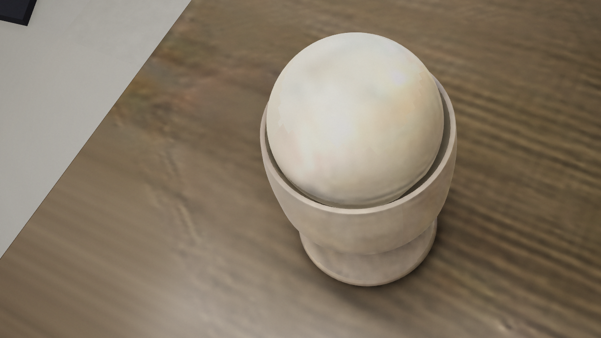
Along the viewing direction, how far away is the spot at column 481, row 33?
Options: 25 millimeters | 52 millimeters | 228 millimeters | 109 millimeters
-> 228 millimeters
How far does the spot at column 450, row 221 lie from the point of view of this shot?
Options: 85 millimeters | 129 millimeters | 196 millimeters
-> 196 millimeters
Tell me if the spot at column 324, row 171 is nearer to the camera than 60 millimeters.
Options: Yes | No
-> No
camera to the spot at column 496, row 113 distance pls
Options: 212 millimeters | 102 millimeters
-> 212 millimeters
